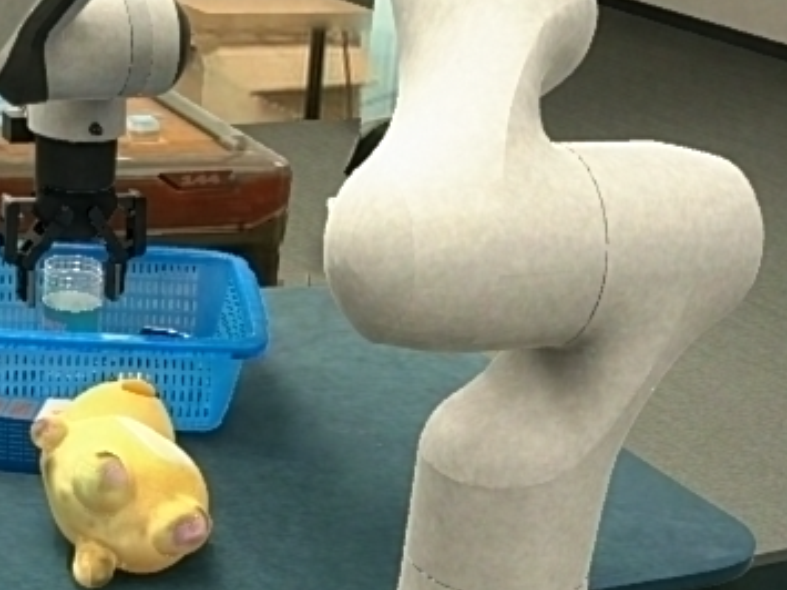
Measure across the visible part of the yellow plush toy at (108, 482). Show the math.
Physical size ≈ 11.1 cm
Opposite edges: (49, 504), (187, 455)
Apparent size = √((187 - 49)² + (504 - 455)²) = 146 px
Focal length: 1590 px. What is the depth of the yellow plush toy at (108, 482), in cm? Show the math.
Distance from the camera = focal length · physical size / apparent size = 1590 · 11.1 / 146 = 120.9 cm
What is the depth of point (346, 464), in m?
1.42
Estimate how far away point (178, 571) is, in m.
1.22
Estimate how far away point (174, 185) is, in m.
2.25
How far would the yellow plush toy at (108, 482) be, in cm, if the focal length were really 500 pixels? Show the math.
Distance from the camera = focal length · physical size / apparent size = 500 · 11.1 / 146 = 38.0 cm
